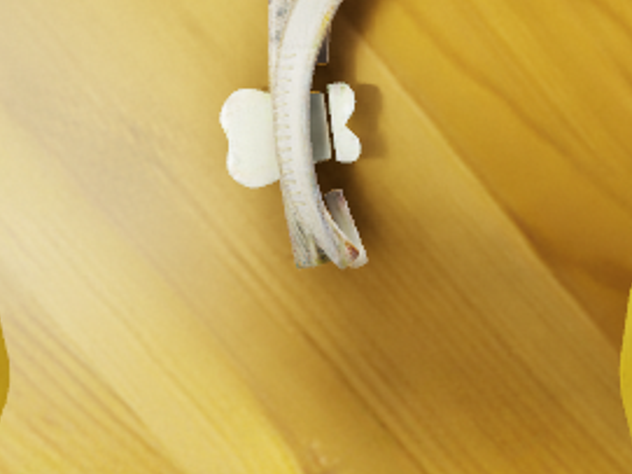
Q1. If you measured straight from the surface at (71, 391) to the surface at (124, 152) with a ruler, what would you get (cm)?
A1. approx. 4.7 centimeters

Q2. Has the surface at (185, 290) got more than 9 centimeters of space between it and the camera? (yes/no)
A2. yes

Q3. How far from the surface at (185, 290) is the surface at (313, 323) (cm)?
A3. approx. 2.5 centimeters

